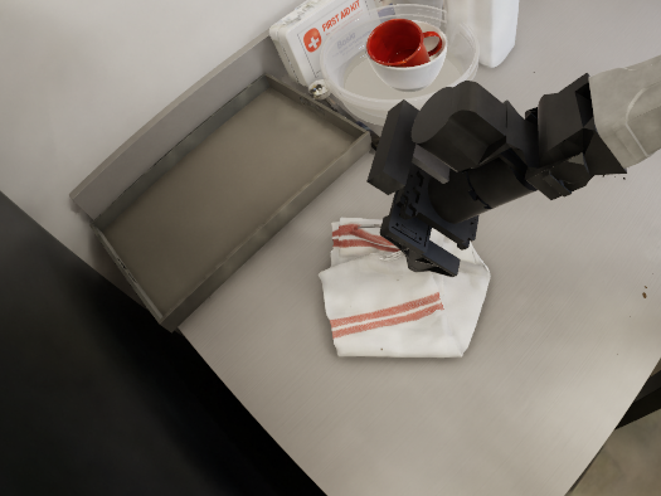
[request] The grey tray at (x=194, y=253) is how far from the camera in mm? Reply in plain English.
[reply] Somewhere near 714 mm.
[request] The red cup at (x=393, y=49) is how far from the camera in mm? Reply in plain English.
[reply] Somewhere near 769 mm.
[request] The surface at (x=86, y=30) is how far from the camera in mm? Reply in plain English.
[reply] Somewhere near 582 mm.
